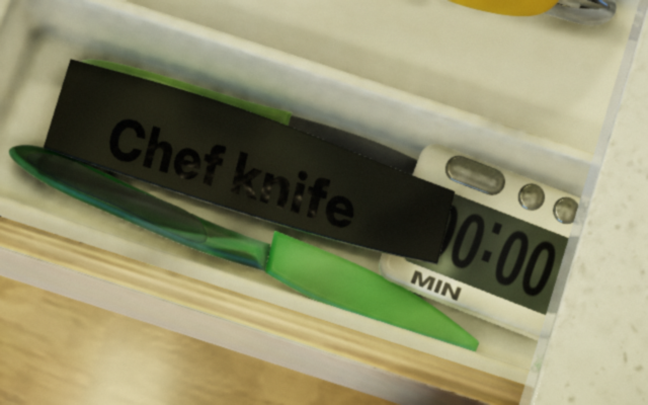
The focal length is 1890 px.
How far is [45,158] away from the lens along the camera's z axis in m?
0.794

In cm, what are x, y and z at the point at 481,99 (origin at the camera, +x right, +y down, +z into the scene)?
(6.8, -4.4, 81.4)

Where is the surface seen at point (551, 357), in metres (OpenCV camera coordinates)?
(0.077, 0.052, 0.638)

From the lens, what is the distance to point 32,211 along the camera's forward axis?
75.6 cm

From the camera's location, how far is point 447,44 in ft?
2.683

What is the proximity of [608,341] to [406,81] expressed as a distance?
0.688ft

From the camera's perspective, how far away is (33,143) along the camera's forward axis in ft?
2.647

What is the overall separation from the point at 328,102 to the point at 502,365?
134mm

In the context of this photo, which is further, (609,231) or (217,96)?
(217,96)

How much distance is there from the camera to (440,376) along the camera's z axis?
0.705 m

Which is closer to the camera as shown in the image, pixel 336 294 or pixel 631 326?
pixel 631 326

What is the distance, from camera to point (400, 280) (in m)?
0.785

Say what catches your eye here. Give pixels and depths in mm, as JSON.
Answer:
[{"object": "black knife sheath", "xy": [358, 186], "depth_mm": 786}, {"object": "green knife", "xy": [337, 279], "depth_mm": 790}, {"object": "open drawer", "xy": [457, 381], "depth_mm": 705}]

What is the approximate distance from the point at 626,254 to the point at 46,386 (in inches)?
37.85

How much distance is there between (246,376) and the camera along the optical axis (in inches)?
60.81

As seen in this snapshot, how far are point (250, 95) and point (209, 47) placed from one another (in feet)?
0.136

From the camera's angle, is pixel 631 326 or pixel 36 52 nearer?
pixel 631 326

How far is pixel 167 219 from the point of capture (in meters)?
0.789
